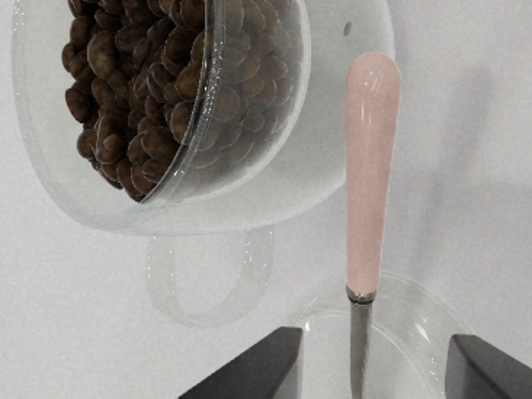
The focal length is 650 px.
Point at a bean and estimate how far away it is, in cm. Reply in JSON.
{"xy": [103, 60], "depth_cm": 16.7}
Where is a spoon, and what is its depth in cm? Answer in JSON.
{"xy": [374, 132], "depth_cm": 14.2}
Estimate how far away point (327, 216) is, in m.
0.22
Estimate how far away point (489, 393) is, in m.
0.09
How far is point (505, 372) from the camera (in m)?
0.09
